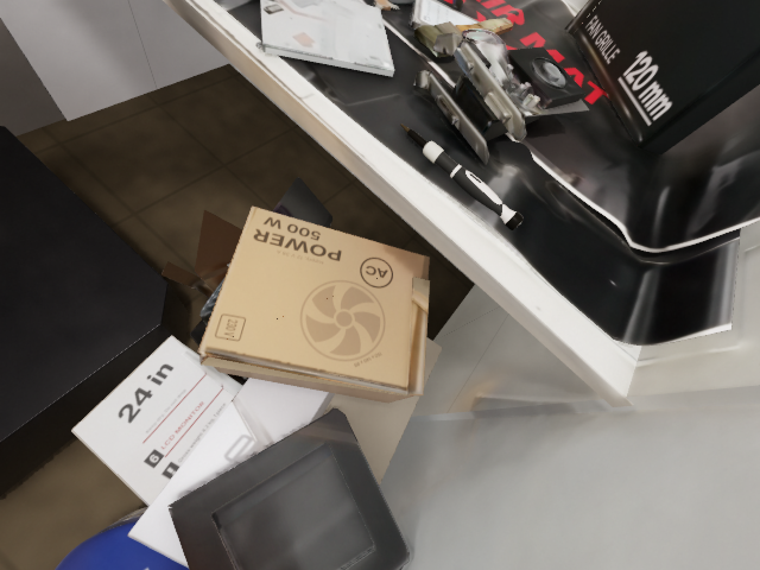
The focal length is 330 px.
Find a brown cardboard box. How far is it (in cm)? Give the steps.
Location: (374, 339)
Endpoints: (222, 285), (426, 343)
Size in the image = √((426 - 222)² + (343 - 285)²) = 212 px
Physical size ≈ 23.2 cm
Depth = focal length · physical size / size in the image = 330 · 23.2 / 212 = 36.1 cm
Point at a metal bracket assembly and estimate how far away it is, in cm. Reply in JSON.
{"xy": [468, 109], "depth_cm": 32.8}
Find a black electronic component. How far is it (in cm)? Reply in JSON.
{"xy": [520, 83], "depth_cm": 32.7}
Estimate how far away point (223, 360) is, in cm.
32.0
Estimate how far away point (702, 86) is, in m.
0.364
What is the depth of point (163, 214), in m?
0.958
